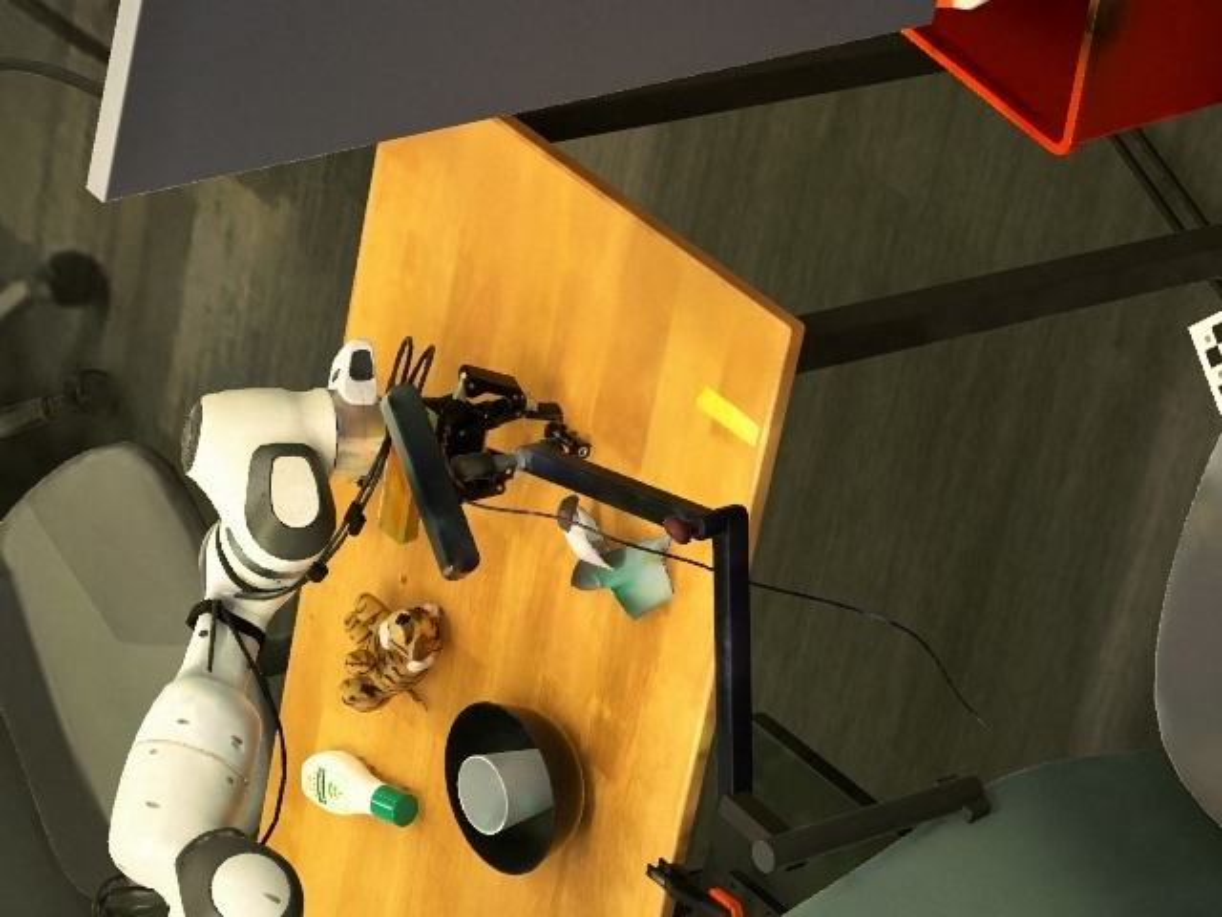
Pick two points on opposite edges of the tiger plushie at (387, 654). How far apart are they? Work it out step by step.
Actual size ~ 8.1 cm
Opposite edges: (355, 651), (435, 660)
Size in the image = sqrt((435 - 355)**2 + (660 - 651)**2) = 81 px
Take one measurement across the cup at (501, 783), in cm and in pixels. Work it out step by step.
Actual size ~ 7.0 cm
Opposite edges: (492, 753), (515, 823)
Size in the image = sqrt((515 - 492)**2 + (823 - 753)**2) = 74 px
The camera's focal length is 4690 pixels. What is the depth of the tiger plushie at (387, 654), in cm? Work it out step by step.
Distance from the camera = focal length * actual size / size in the image = 4690 * 8.1 / 81 = 469.0 cm
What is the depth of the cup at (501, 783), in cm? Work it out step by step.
Distance from the camera = focal length * actual size / size in the image = 4690 * 7.0 / 74 = 443.6 cm
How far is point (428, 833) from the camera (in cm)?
473.9
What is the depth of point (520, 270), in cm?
444.8
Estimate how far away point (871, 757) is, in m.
5.33
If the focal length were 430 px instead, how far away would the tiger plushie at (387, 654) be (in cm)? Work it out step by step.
Distance from the camera = focal length * actual size / size in the image = 430 * 8.1 / 81 = 43.0 cm
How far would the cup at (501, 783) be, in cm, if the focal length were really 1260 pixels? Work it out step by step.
Distance from the camera = focal length * actual size / size in the image = 1260 * 7.0 / 74 = 119.2 cm
